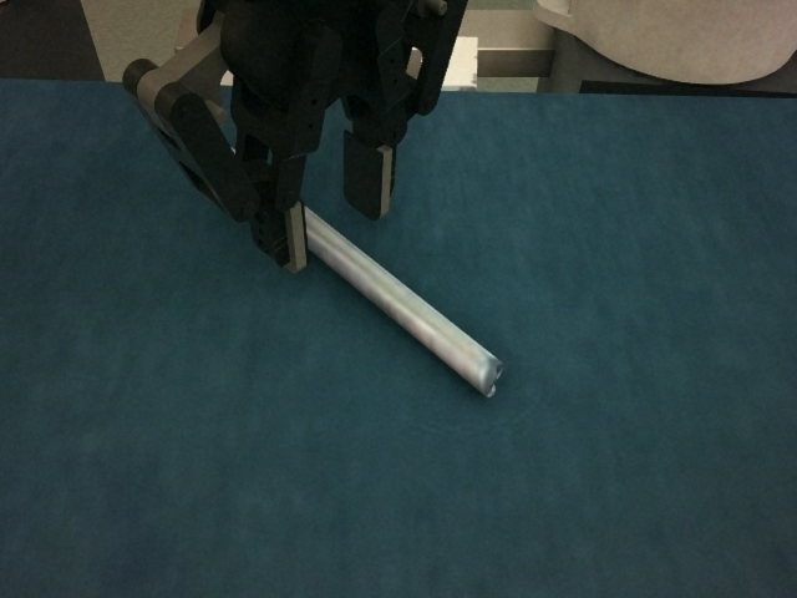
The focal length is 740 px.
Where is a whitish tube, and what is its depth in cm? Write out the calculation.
Pixel: (390, 297)
Opposite edges: (387, 314), (408, 289)
Span in the image = √((408 - 387)² + (314 - 289)²) = 33 px
Actual span ≈ 1.4 cm
Distance = focal length × actual span / span in the image = 740 × 1.4 / 33 = 31.4 cm
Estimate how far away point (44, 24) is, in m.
0.516
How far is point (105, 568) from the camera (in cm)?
24.6
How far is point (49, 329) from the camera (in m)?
0.307
